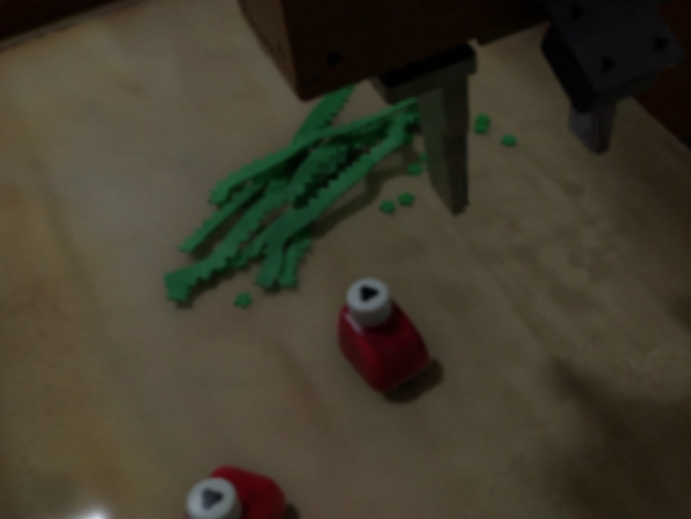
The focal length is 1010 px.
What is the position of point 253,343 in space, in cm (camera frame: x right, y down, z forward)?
(-3.5, 3.2, 39.0)

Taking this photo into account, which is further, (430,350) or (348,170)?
(348,170)

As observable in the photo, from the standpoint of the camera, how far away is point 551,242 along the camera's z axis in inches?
15.93

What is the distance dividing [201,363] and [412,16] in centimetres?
18.7

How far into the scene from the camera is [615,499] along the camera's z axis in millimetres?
330

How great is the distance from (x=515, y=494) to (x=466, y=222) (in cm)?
12.5

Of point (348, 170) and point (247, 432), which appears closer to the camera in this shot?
point (247, 432)

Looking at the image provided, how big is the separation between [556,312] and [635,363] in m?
0.037

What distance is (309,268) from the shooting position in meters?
0.411

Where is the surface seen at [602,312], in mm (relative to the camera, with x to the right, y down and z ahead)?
(98, 20, 379)

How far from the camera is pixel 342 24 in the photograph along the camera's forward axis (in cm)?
23.7

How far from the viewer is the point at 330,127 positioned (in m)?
0.456

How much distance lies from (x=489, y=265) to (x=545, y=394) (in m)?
0.064

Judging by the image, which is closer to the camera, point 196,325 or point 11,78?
point 196,325

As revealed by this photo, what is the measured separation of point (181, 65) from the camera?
0.506 metres

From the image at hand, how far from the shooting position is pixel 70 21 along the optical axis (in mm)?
540

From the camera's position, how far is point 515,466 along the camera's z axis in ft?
1.123
